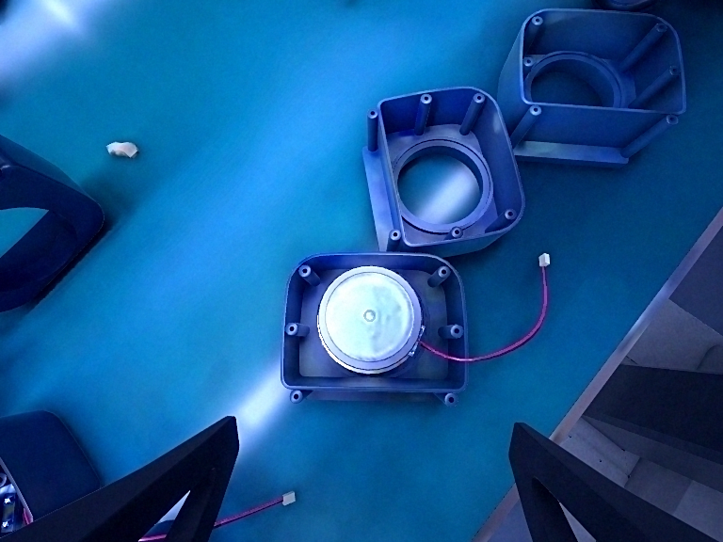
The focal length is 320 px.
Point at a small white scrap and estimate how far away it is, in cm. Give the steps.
Pixel: (120, 149)
Edge pixels: (106, 147), (139, 151)
Size in the image = sqrt((139 - 106)^2 + (151 - 147)^2) = 33 px
True size: about 2.0 cm
Depth = focal length * true size / size in the image = 320 * 2.0 / 33 = 19.4 cm
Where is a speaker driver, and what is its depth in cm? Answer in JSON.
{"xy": [369, 323], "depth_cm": 13.7}
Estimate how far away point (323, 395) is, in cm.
16.2
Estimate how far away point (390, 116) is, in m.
0.17
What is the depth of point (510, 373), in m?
0.17
